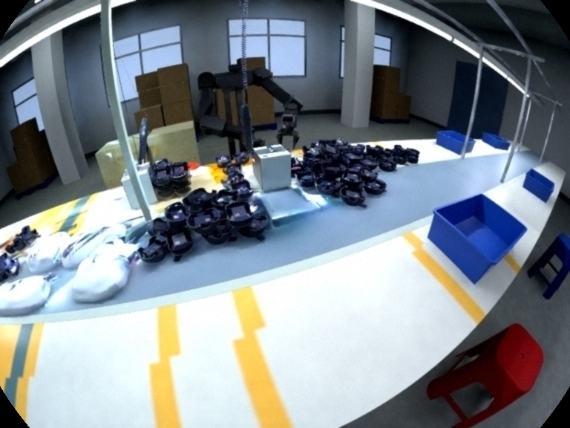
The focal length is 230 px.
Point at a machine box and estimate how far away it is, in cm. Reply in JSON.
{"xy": [269, 157], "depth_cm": 84.3}
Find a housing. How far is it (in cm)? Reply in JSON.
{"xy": [177, 243], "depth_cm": 62.6}
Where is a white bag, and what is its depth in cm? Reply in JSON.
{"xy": [99, 281], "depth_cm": 47.0}
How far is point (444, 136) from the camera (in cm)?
147.1
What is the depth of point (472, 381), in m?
0.510
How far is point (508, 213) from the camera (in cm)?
59.2
